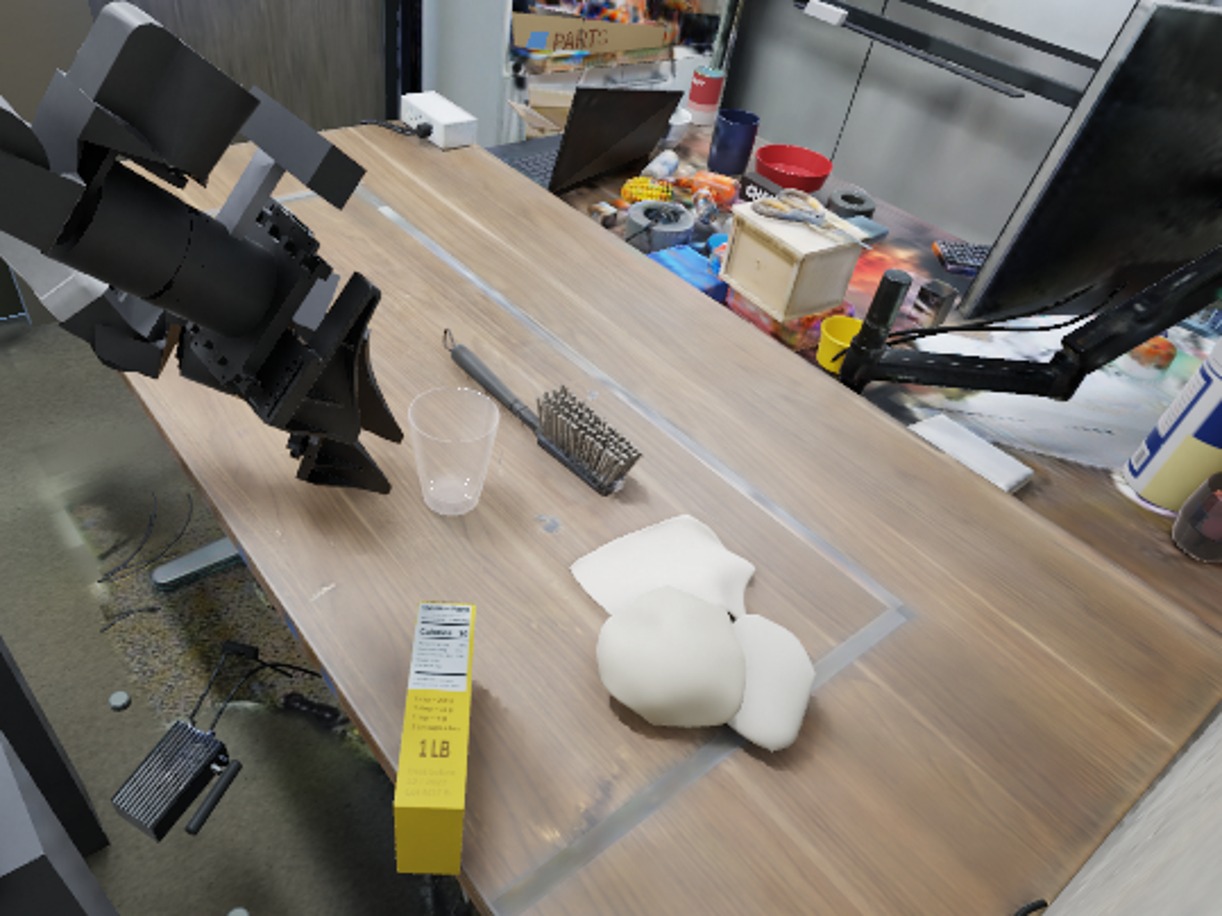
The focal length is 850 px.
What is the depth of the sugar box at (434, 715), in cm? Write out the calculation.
Real size ≈ 18.9 cm
Opposite edges: (425, 872), (441, 601)
Size in the image = √((441 - 425)² + (872 - 601)²) = 271 px
Depth = focal length · real size / size in the image = 850 · 18.9 / 271 = 59.3 cm
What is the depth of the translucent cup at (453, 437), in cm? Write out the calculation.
Real size ≈ 12.2 cm
Opposite edges: (453, 387), (453, 514)
Size in the image = 514 - 387 = 127 px
Depth = focal length · real size / size in the image = 850 · 12.2 / 127 = 81.7 cm
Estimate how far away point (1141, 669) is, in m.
0.793
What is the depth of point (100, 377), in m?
2.327
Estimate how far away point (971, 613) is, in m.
0.822
